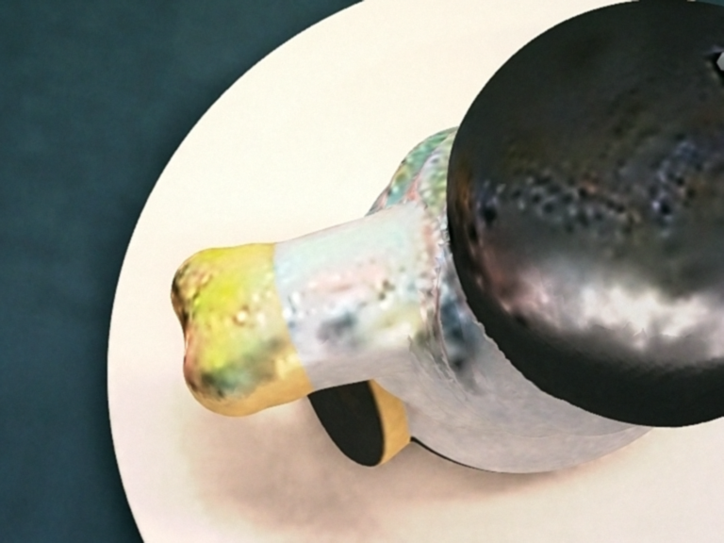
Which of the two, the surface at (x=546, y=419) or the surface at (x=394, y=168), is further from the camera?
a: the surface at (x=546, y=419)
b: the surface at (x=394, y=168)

b

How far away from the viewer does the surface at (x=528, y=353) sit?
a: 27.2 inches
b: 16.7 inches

b

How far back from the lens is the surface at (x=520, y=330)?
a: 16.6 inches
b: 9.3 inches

a

